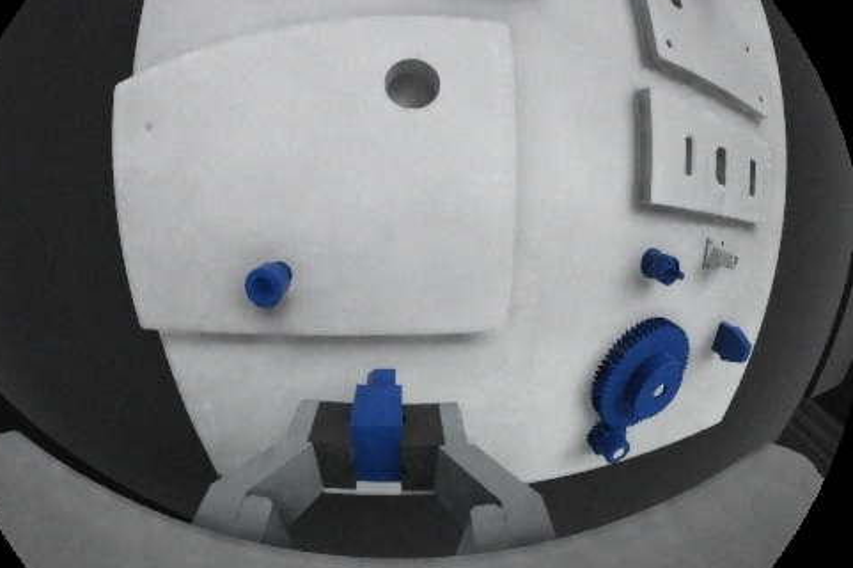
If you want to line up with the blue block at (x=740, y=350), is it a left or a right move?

Right

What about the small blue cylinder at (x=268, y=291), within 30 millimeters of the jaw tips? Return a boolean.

False

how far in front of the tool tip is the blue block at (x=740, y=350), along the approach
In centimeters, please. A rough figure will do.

2 centimeters

